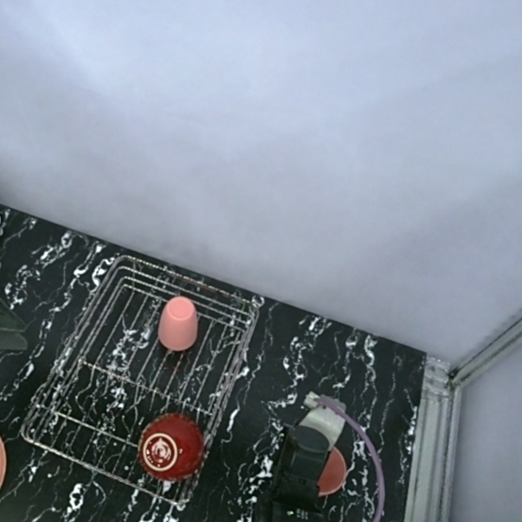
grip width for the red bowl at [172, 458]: 11.3 centimetres
